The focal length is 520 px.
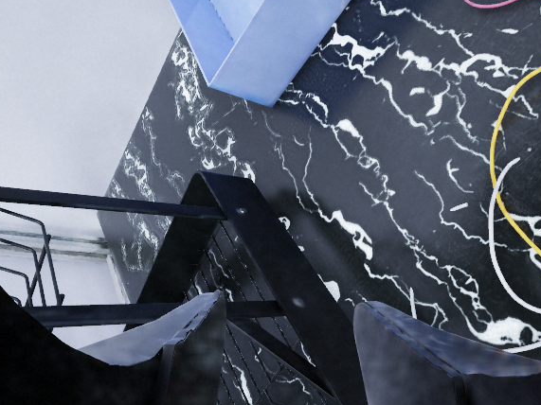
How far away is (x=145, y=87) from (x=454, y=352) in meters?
0.671

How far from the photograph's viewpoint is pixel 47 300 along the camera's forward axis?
2.229ft

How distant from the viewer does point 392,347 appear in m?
0.100

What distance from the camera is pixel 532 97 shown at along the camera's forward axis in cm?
30.0

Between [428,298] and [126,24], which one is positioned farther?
[126,24]

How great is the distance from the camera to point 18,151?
2.191 feet

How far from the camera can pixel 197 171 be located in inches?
17.02

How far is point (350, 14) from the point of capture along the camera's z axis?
426 mm

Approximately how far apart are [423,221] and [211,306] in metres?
0.256

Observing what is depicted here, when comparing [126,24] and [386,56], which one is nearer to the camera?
[386,56]

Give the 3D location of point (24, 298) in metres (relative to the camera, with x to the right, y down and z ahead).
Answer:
(-0.312, 0.122, 0.662)

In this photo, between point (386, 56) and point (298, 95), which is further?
point (298, 95)

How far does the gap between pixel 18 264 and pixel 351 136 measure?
0.522 m

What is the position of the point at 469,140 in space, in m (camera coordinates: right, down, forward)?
(0.126, -0.039, 0.326)

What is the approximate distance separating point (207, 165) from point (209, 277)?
0.121m

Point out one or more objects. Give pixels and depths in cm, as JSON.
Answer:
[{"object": "black rack", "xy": [262, 230], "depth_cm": 39.4}, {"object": "white cable", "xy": [521, 302], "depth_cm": 27.0}]

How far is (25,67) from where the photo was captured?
24.11 inches

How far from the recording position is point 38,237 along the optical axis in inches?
28.75
